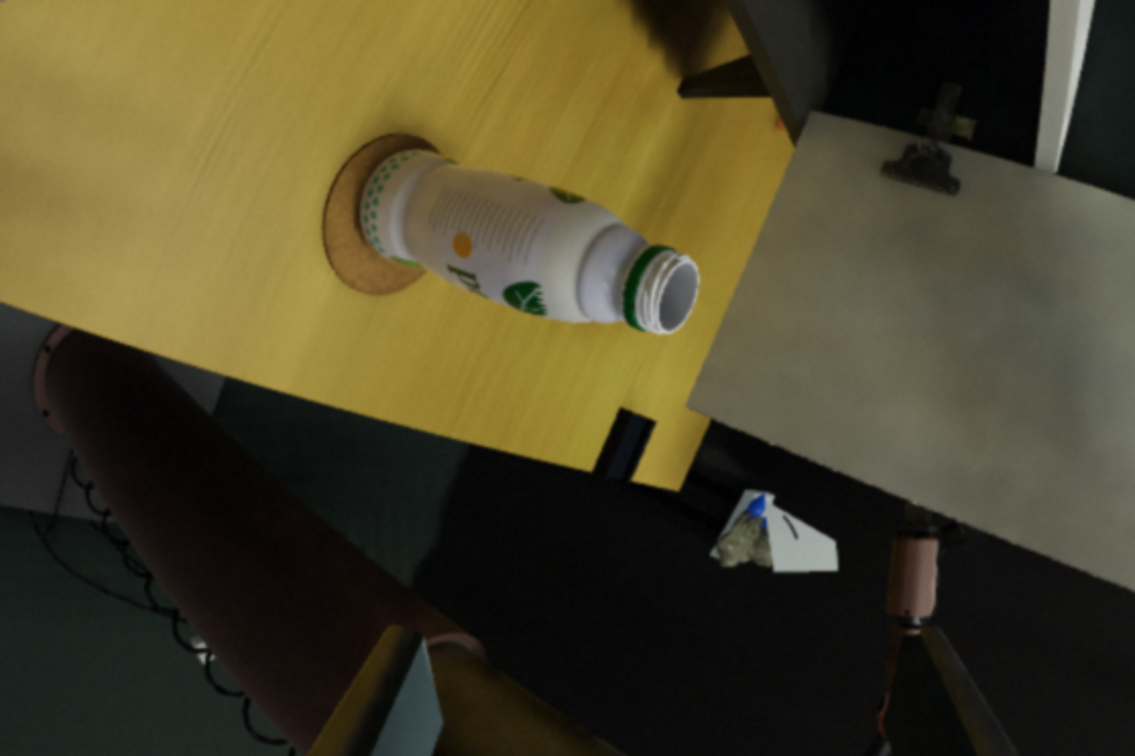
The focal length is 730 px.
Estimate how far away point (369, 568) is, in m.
0.56
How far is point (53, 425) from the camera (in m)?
0.81
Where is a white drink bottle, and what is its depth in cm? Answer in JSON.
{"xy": [401, 206], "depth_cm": 37.1}
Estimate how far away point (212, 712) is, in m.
1.23
